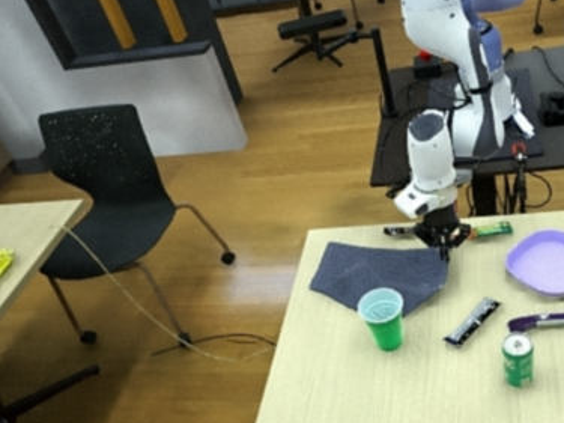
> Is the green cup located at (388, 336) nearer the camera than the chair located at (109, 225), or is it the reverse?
The green cup.
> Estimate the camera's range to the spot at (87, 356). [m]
2.58 m.
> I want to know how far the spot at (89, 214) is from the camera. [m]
2.66 m.
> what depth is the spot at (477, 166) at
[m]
1.48 m.
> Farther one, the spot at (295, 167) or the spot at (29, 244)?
The spot at (295, 167).
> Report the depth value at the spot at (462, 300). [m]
1.30 m.
